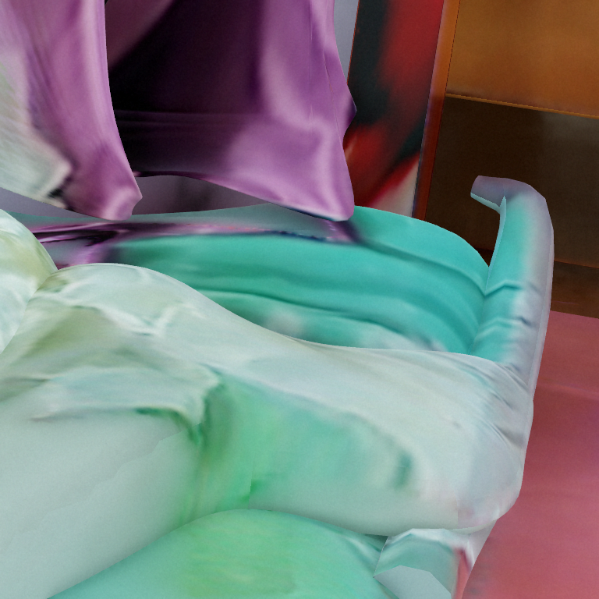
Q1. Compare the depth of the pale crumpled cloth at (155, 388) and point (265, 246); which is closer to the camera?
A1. pale crumpled cloth at (155, 388)

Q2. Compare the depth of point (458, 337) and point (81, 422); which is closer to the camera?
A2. point (81, 422)

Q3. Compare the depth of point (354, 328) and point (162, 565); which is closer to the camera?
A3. point (162, 565)

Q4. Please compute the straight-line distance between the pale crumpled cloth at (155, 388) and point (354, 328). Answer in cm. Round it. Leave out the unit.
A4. 25

